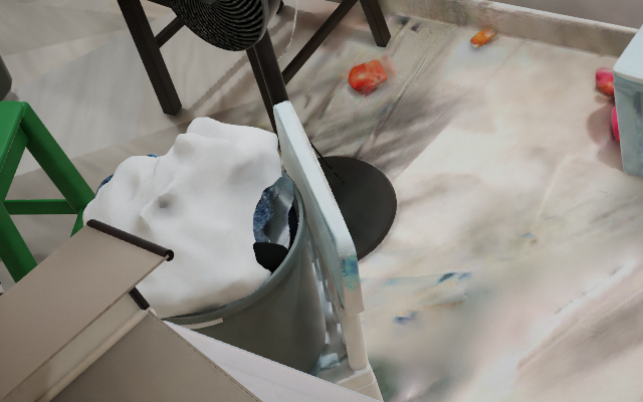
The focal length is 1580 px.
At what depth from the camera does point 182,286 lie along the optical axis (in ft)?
7.780

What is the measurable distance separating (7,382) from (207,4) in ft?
4.655

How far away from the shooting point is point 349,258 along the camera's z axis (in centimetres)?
239.0

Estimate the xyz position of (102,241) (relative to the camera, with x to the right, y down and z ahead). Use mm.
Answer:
(-237, 44, 1719)

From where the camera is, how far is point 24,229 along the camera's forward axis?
3.456 meters

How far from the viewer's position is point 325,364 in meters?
2.670

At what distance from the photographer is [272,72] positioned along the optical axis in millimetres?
2974

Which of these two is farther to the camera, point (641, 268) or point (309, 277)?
point (641, 268)

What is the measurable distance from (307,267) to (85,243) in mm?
849

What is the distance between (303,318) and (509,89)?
104.7 centimetres

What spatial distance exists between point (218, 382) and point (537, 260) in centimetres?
145.8

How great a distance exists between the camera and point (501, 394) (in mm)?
2907

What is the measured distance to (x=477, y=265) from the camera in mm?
3117

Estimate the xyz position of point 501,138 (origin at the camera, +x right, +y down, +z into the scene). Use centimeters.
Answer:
(37.9, -13.2, 332.7)

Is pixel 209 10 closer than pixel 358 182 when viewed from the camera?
Yes

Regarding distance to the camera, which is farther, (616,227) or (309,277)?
(616,227)

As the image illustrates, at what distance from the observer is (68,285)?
1673mm
